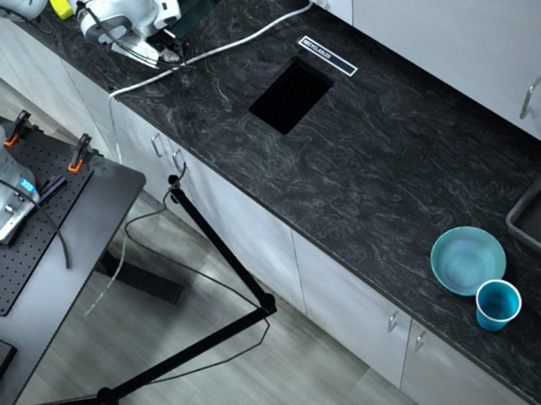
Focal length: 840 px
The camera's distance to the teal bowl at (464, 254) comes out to 1.99 metres.
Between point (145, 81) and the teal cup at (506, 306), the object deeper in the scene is point (145, 81).
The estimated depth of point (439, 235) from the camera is 2.03 metres.
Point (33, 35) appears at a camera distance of 2.44 metres.
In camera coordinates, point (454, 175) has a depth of 2.09 metres.
